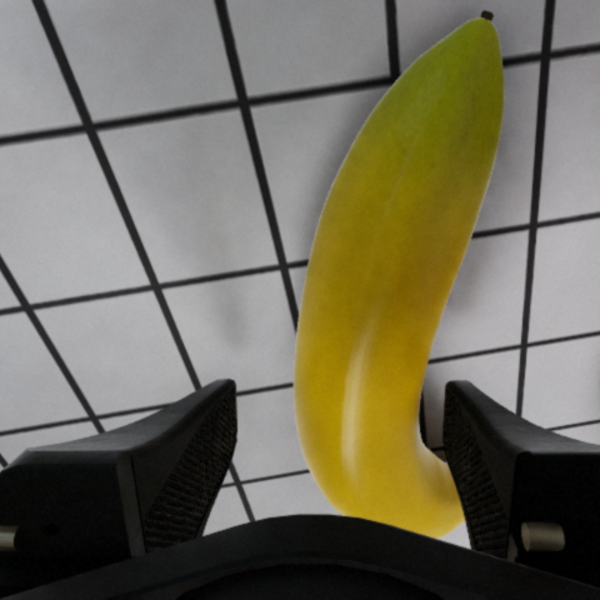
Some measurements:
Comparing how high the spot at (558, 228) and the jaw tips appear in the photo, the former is higher.
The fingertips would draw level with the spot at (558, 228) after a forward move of 15 mm.
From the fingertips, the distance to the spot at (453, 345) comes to 47 mm.
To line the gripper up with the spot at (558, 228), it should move 69 mm to the right and 56 mm up.
